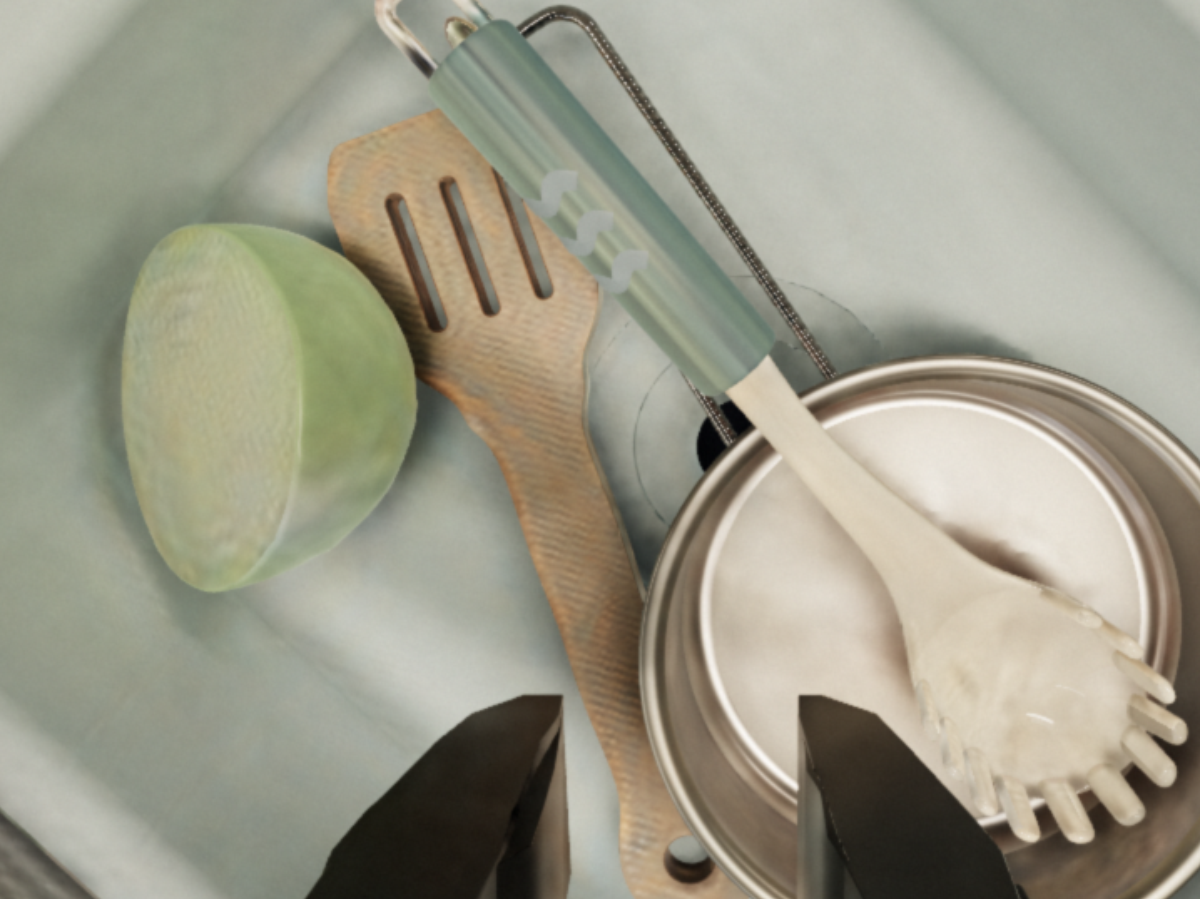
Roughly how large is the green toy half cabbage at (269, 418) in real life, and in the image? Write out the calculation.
True size ~ 5.3 cm
Edge pixels: (269, 227), (269, 577)
Size in pixels = 577 - 227 = 350 px
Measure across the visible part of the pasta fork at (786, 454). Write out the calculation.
True size ~ 16.0 cm
Edge pixels: (431, 99), (1144, 812)
Size in pixels = sqrt((1144 - 431)**2 + (812 - 99)**2) = 1008 px
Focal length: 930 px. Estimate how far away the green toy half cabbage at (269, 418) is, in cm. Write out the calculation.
Distance = focal length * true size / size in pixels = 930 * 5.3 / 350 = 14.1 cm
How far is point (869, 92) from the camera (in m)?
0.167
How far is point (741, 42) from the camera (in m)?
0.167
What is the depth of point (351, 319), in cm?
13.9
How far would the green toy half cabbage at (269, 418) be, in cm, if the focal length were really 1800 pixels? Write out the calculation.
Distance = focal length * true size / size in pixels = 1800 * 5.3 / 350 = 27.3 cm
